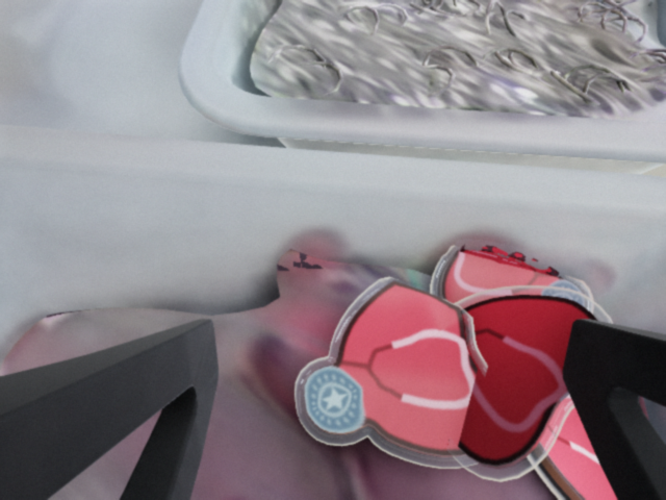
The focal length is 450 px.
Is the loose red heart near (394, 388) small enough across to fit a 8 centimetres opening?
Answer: yes
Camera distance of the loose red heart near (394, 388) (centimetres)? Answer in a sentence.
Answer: The loose red heart near (394, 388) is at a depth of 12.1 centimetres.
